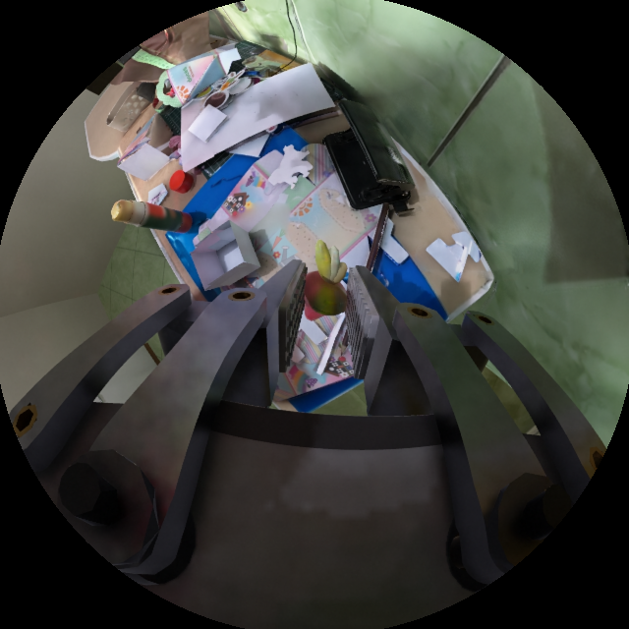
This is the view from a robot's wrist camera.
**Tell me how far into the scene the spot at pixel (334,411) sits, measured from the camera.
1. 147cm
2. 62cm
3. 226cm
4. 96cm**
1

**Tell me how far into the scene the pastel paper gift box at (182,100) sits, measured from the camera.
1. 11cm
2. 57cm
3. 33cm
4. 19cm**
4

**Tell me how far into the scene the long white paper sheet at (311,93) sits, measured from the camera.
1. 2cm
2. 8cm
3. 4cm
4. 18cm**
4

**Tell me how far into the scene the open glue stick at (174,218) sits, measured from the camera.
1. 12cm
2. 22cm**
2

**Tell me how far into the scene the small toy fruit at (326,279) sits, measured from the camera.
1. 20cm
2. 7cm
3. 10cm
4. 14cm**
3

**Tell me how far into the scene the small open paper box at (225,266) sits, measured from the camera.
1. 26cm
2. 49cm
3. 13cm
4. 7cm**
1

